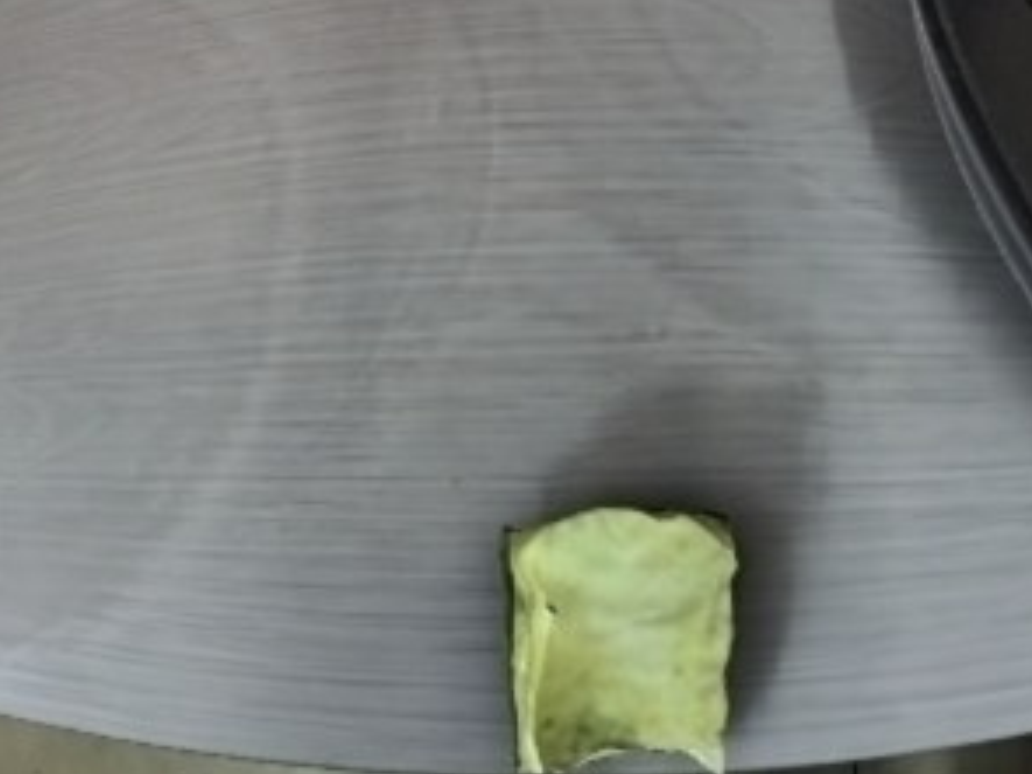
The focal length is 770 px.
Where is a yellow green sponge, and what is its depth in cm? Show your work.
Position in the image: (592, 635)
Edges: (504, 642), (730, 642)
Span in pixels = 730 - 504 = 226 px
True span ≈ 5.4 cm
Depth = focal length · true span / span in pixels = 770 · 5.4 / 226 = 18.4 cm
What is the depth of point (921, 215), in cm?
21.2
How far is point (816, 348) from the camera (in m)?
0.20
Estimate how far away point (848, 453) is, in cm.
20.0
